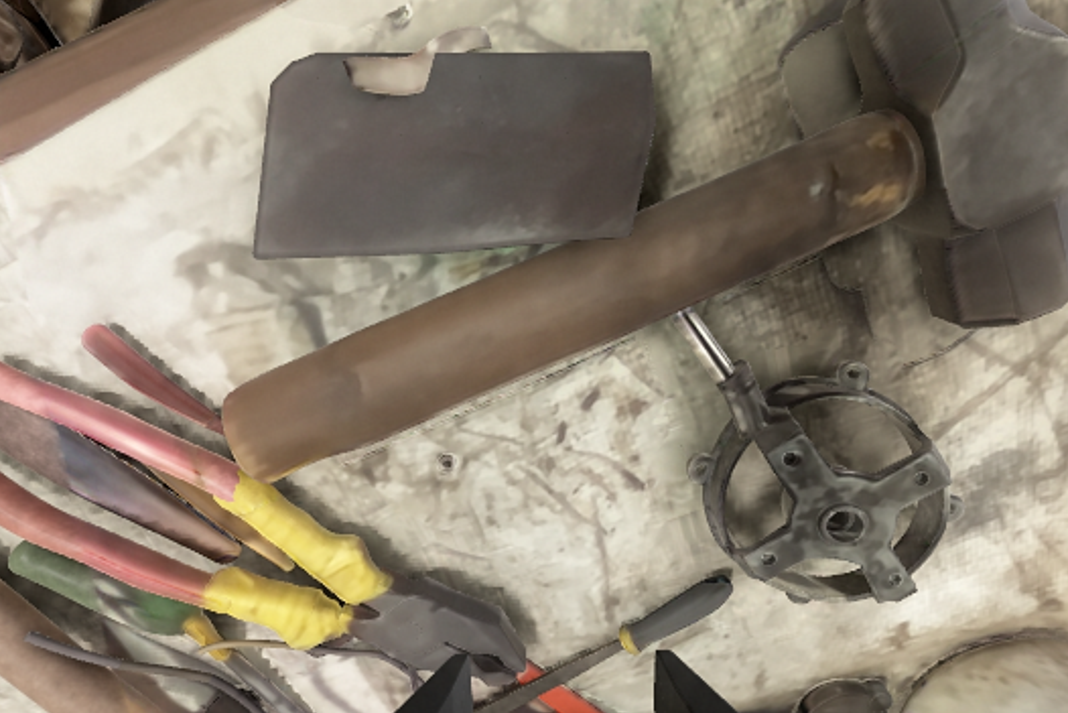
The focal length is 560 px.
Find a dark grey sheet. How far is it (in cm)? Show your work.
Location: (331, 143)
Edges: (262, 156), (649, 153)
Size in pixels = sqrt((649 - 262)^2 + (156 - 153)^2) = 387 px
Physical size: about 12.2 cm
Distance from the camera = focal length * physical size / size in pixels = 560 * 12.2 / 387 = 17.7 cm
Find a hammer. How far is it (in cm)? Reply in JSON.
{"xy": [973, 161], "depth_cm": 15.2}
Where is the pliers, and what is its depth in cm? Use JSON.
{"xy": [398, 618], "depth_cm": 23.7}
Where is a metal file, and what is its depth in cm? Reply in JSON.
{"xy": [709, 588], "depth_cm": 24.4}
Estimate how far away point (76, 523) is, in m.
0.220
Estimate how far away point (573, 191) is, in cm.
16.6
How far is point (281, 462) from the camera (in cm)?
18.7
